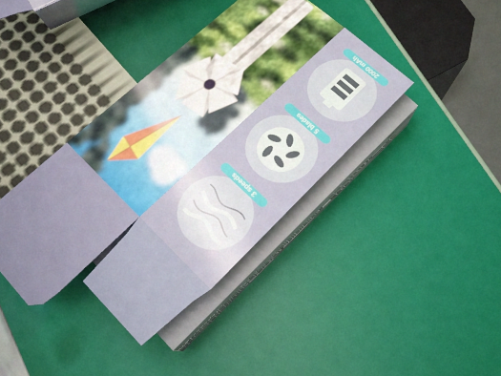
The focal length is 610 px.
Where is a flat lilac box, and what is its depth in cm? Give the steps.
Pixel: (280, 122)
Opposite edges: (34, 305), (352, 34)
Size in pixels = √((352 - 34)² + (305 - 34)²) = 418 px
Real size ≈ 26.3 cm
Depth = focal length · real size / size in pixels = 610 · 26.3 / 418 = 38.4 cm
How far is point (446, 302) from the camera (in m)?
0.423
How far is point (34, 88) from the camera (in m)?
0.455
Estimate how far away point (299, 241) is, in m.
0.431
